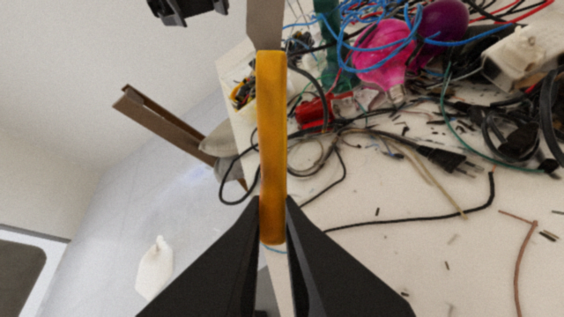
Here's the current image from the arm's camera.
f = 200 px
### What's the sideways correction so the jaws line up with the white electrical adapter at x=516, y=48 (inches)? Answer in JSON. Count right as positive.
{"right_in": 10.1}

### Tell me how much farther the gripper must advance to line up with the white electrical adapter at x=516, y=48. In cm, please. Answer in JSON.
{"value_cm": 13.2}

